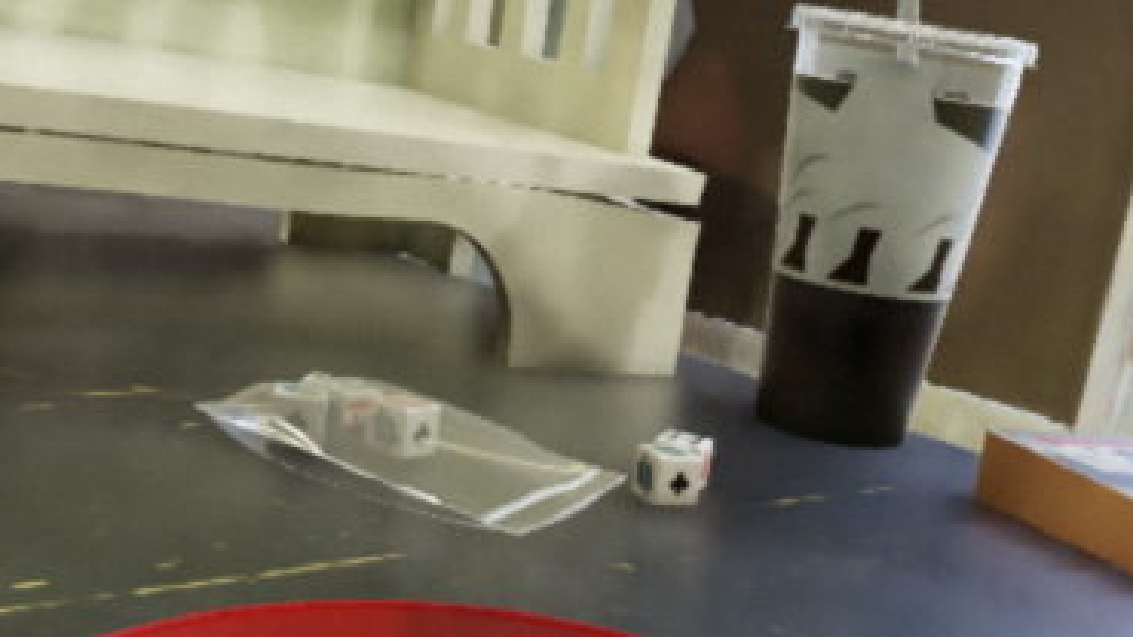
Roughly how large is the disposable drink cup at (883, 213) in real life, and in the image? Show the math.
Real size: about 14.9 cm
Opposite edges: (844, 447), (911, 46)
Size in the image = sqrt((911 - 844)^2 + (447 - 46)^2) = 407 px
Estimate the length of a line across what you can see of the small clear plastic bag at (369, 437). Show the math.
Real size: about 10.7 cm
Opposite edges: (236, 393), (581, 508)
Size in the image = sqrt((581 - 236)^2 + (508 - 393)^2) = 364 px
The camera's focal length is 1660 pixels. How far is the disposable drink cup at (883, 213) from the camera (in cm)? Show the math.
Distance = focal length * real size / size in the image = 1660 * 14.9 / 407 = 60.8 cm
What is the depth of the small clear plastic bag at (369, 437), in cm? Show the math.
Distance = focal length * real size / size in the image = 1660 * 10.7 / 364 = 48.8 cm
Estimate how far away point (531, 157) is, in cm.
63.9
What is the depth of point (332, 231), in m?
0.869
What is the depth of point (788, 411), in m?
0.635
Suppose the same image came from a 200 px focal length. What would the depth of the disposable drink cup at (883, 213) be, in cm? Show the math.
Distance = focal length * real size / size in the image = 200 * 14.9 / 407 = 7.3 cm
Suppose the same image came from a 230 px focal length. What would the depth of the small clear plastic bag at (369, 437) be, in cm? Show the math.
Distance = focal length * real size / size in the image = 230 * 10.7 / 364 = 6.8 cm
